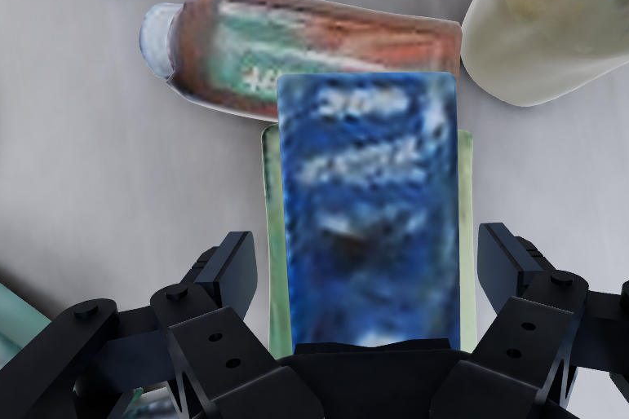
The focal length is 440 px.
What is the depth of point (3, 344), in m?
0.210
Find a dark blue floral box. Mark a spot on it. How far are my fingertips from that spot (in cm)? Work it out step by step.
Where the fingertips would meet: pixel (366, 249), depth ≈ 15.6 cm
Dark blue floral box: pixel (373, 205), depth ≈ 12.4 cm
Forward = object depth - fingertip depth = 12.4 - 15.6 = -3.2 cm
Right of the fingertips ≈ 0.2 cm
Down from the fingertips ≈ -1.7 cm
Total distance = sqrt(forward^2 + right^2 + down^2) = sqrt((-3.2)^2 + 0.2^2 + (-1.7)^2) = 3.6 cm
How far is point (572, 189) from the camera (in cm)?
26.3
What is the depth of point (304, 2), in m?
0.213
